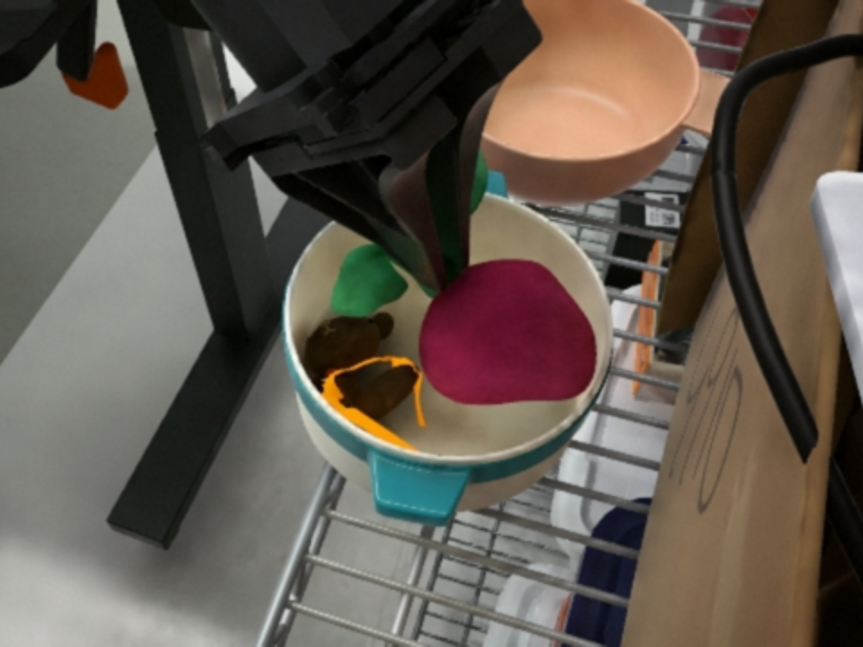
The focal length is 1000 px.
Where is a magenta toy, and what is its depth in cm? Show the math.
Position in the image: (500, 329)
Endpoints: (421, 331), (589, 322)
Apparent size = √((589 - 421)² + (331 - 322)²) = 168 px
True size ≈ 6.1 cm
Distance from the camera = focal length · true size / apparent size = 1000 · 6.1 / 168 = 36.3 cm
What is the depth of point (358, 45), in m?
0.272
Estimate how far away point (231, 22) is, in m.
0.286
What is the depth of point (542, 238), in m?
0.407
